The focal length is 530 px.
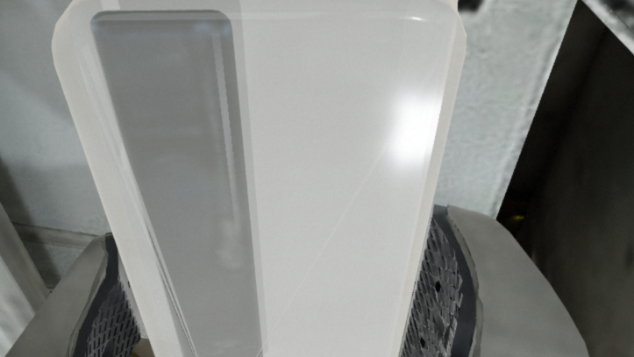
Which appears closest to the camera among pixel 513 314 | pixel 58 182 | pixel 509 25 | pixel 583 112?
pixel 513 314

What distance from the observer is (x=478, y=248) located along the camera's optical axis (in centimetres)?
8.2

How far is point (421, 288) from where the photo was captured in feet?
0.327

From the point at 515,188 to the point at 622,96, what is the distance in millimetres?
101

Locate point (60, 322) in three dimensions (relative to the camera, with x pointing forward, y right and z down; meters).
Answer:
(0.093, -0.045, 0.026)

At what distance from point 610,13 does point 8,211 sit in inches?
6.59

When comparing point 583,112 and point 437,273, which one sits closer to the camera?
point 437,273

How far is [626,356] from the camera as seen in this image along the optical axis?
190mm

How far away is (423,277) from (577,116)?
0.673 feet

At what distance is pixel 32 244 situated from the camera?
166 mm

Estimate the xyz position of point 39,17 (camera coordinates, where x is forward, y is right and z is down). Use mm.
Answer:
(112, -60, -35)

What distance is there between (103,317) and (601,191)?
20.8 centimetres

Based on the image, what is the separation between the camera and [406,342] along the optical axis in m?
0.113

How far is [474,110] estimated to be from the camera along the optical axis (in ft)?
0.364

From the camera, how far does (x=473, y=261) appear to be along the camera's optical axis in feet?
0.264

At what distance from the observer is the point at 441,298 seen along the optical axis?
0.297 ft

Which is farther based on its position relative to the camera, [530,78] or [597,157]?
[597,157]

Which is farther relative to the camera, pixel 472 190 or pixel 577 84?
pixel 577 84

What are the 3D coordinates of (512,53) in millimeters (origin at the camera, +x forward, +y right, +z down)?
(102, 38, -24)

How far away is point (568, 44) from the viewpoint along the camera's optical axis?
250mm

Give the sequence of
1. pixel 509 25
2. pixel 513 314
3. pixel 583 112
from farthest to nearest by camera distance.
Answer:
1. pixel 583 112
2. pixel 509 25
3. pixel 513 314

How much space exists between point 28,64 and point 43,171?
3.4cm

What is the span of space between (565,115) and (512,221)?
72 millimetres
